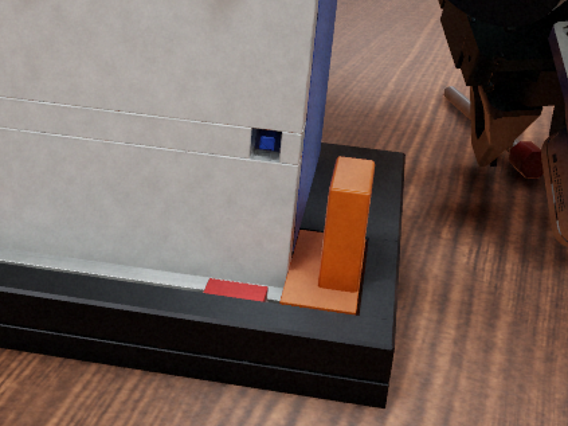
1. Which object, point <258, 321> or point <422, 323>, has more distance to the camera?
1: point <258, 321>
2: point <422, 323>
2
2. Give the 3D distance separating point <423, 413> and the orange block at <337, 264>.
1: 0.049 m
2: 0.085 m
1
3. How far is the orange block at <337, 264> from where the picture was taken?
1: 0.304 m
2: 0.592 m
1
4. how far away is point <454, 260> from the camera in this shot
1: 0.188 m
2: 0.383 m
2
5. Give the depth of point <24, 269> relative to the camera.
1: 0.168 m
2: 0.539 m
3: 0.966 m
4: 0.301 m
4
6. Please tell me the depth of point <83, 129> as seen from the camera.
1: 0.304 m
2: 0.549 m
1
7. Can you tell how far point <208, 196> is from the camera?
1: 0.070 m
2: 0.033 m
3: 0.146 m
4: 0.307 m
4
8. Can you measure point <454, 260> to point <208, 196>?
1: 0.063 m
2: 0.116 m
2
